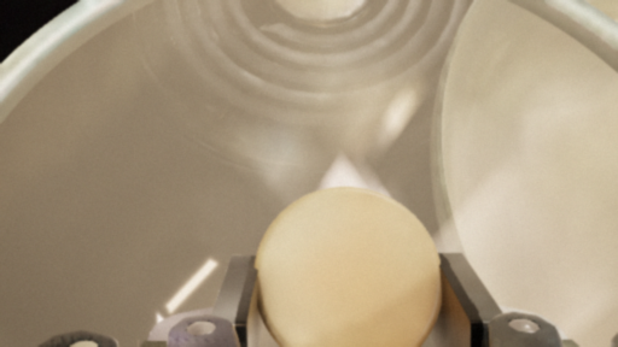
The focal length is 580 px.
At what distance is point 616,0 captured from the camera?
0.314m

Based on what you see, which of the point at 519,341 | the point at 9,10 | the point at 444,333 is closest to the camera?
the point at 519,341

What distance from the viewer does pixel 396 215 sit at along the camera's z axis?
138mm

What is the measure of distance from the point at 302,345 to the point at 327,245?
0.023m

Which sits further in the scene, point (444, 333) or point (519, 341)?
point (444, 333)

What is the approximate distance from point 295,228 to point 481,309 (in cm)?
4.6

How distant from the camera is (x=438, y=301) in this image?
0.431ft

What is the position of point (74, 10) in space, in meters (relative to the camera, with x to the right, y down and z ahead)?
(-0.074, -0.051, 0.181)

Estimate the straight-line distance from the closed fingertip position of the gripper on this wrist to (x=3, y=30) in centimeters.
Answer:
27.4

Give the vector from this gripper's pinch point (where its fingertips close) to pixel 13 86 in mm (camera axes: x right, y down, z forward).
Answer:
(-98, -56, 26)

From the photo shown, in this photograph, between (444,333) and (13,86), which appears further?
(13,86)

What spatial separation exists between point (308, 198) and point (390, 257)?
0.079 feet

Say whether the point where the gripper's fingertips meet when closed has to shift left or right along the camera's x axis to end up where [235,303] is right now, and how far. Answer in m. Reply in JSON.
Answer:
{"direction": "left", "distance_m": 0.024}

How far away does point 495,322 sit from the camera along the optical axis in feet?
0.332

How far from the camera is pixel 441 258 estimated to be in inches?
5.45

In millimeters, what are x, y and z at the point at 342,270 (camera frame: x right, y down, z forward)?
(8, 22, 133)

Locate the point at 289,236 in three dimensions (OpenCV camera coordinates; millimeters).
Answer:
(-5, 15, 136)

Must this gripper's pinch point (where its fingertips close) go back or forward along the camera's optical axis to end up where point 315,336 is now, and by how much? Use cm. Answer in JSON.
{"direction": "back", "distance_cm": 2.0}

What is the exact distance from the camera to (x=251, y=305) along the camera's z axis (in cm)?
11.9

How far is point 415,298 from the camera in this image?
0.431 ft

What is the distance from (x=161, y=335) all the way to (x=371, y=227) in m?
0.054

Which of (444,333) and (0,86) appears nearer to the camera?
(444,333)

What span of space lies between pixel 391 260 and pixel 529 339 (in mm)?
43

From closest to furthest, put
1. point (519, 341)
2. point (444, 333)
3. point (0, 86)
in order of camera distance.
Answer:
point (519, 341) → point (444, 333) → point (0, 86)

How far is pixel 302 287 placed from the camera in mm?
132

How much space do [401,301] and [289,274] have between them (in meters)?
0.026

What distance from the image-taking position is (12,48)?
0.319m
